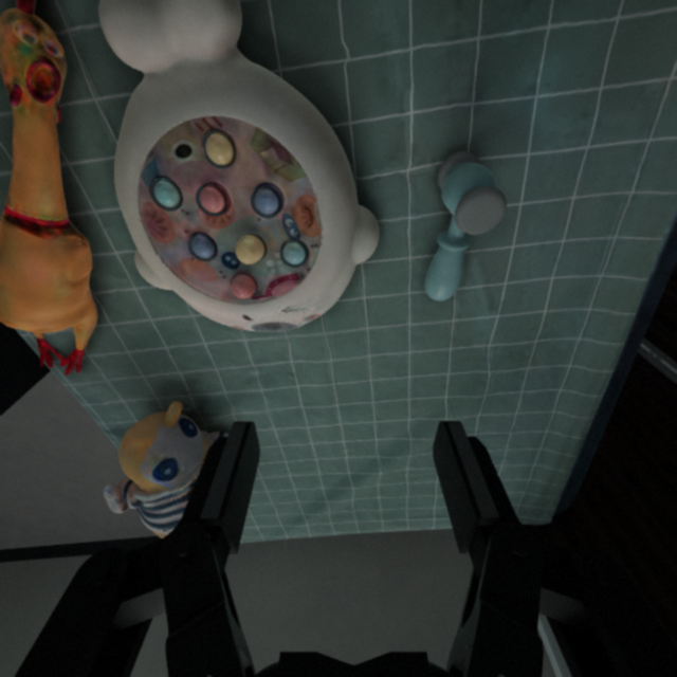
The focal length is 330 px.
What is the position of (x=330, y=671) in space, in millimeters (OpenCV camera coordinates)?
(-2, 68, 67)

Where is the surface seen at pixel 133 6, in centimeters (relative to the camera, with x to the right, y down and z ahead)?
(-11.6, -18.8, 18.7)

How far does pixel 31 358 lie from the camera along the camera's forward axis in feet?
1.862

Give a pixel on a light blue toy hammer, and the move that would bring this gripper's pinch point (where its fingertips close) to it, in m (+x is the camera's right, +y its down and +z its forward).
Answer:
(472, 182), offset (0.093, -0.149, 0.107)

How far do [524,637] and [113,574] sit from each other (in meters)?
0.093

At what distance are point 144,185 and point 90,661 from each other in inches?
10.57

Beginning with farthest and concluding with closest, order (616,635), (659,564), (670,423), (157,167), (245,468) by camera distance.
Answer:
1. (670,423)
2. (659,564)
3. (157,167)
4. (245,468)
5. (616,635)

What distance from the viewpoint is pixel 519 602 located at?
7.5 cm

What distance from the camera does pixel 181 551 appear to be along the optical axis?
0.270 feet

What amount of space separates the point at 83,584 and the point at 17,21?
12.63 inches

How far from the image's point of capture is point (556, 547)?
0.292 ft

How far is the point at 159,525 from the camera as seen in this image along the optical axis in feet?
1.322

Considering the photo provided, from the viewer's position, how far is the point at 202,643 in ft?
0.215

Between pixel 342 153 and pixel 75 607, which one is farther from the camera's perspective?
pixel 342 153

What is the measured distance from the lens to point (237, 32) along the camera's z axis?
205 millimetres

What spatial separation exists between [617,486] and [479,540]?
73.2 centimetres

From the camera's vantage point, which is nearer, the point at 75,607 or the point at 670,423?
the point at 75,607

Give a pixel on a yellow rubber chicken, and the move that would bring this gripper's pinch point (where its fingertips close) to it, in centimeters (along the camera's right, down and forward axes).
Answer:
(37, 221), offset (-24.7, -13.2, 13.8)

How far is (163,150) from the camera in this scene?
231 mm
